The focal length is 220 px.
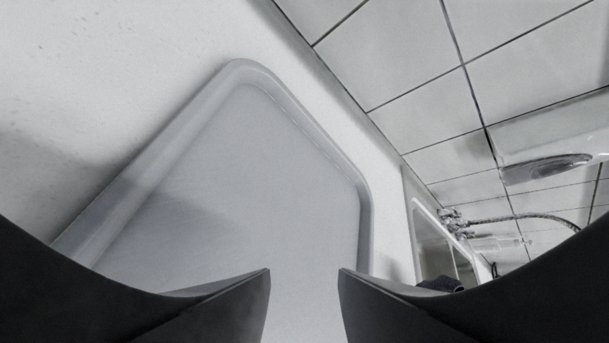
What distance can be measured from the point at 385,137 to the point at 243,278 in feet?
1.951

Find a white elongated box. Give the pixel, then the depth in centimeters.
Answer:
(550, 163), 45.7 centimeters

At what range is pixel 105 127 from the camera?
0.494ft

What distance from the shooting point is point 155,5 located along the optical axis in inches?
8.11

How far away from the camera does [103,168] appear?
14.3 centimetres

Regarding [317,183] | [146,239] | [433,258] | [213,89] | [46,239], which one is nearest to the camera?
[46,239]

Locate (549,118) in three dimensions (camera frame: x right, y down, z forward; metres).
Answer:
(0.507, -0.110, 0.461)

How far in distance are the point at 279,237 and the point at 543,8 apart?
1.650 ft

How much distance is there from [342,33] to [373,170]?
268 mm

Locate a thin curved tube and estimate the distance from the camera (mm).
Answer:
(527, 215), 708 mm

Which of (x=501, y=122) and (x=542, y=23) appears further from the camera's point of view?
(x=501, y=122)

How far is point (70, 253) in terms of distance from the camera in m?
0.108

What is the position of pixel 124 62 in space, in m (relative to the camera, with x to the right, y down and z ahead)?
(-0.139, -0.084, 0.171)

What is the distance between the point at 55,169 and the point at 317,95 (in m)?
0.337

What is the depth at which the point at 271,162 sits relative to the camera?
0.827 ft

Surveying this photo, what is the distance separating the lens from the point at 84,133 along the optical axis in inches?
5.57

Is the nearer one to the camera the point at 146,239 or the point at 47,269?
the point at 47,269

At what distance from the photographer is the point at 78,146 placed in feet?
0.451

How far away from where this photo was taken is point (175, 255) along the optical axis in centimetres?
15.6
